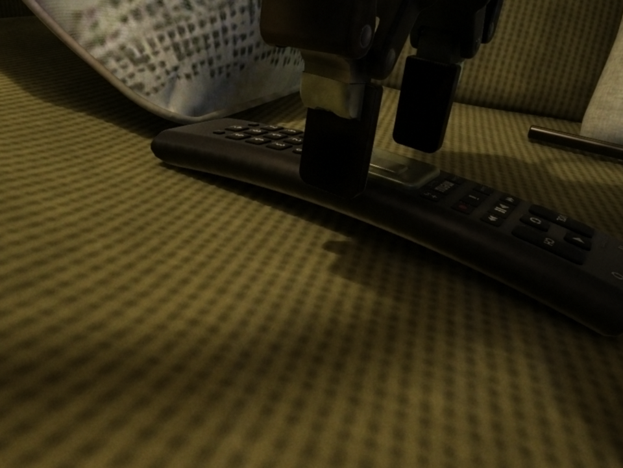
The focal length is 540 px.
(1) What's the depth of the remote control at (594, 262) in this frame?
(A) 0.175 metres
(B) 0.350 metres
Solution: (A)
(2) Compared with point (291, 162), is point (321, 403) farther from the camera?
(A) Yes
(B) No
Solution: (B)
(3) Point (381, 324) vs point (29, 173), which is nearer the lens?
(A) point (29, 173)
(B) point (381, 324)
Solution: (B)
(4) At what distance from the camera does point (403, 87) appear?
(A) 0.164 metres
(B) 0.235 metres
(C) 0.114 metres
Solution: (B)
